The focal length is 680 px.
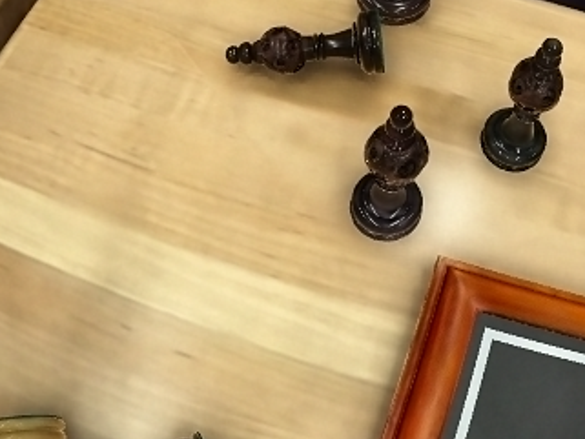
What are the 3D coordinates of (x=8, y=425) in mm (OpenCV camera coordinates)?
(-90, 67, 197)

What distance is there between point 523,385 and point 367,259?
0.077 meters

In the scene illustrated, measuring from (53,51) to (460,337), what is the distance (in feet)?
0.738

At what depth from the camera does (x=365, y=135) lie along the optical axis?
27.9 centimetres

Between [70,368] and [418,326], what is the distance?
0.128 metres

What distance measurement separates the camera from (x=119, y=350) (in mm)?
244

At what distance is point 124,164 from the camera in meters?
0.278

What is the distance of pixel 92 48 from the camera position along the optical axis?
1.002ft

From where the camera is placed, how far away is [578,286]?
246mm

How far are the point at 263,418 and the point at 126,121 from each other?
0.455 ft

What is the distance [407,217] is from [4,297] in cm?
16.1

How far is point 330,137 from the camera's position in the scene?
279mm

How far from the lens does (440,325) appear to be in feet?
0.740

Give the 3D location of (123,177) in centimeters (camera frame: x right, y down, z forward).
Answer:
(-7.0, -1.6, 27.5)

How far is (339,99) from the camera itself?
11.32 inches

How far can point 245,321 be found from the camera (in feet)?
0.813

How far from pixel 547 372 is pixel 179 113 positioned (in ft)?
0.596

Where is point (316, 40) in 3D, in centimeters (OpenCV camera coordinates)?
(1.0, -7.5, 27.8)
